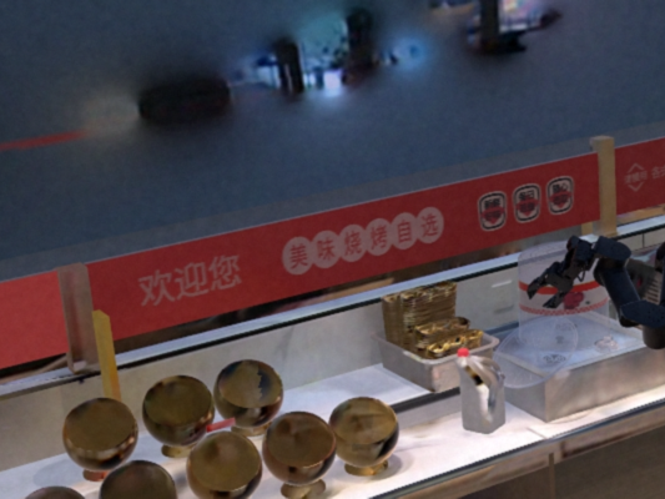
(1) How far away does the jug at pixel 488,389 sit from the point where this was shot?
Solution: About 3.90 m.
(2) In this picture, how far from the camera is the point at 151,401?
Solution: About 3.81 m.
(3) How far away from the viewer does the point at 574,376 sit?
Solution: About 3.99 m.
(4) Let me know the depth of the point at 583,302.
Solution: About 4.13 m.
